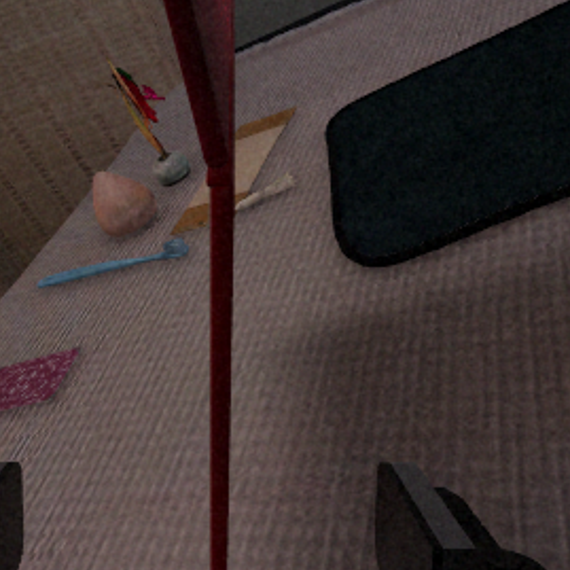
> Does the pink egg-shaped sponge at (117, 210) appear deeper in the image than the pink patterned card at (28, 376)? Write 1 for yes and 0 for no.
1
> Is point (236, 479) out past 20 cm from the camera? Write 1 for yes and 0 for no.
1
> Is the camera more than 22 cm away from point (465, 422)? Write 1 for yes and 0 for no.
1
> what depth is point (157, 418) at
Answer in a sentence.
Measured from the camera, point (157, 418) is 44.8 cm away.
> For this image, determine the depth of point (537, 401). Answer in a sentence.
Looking through the camera, point (537, 401) is about 33.1 cm away.
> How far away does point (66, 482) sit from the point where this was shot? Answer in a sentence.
Looking through the camera, point (66, 482) is about 43.9 cm away.
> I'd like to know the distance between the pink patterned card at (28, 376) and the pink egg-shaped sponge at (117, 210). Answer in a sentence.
The pink patterned card at (28, 376) and the pink egg-shaped sponge at (117, 210) are 19.8 cm apart.
